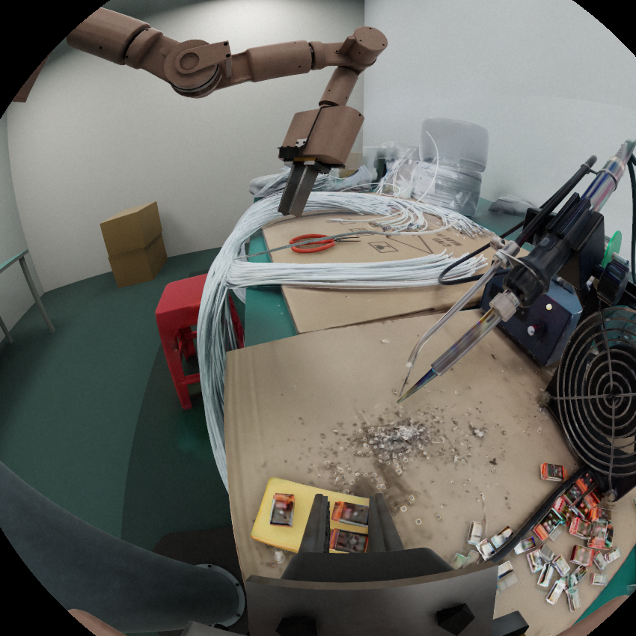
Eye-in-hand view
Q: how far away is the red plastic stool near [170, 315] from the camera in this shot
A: 90.0 centimetres
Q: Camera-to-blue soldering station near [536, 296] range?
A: 10.2 centimetres
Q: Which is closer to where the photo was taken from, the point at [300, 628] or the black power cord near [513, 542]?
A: the point at [300, 628]
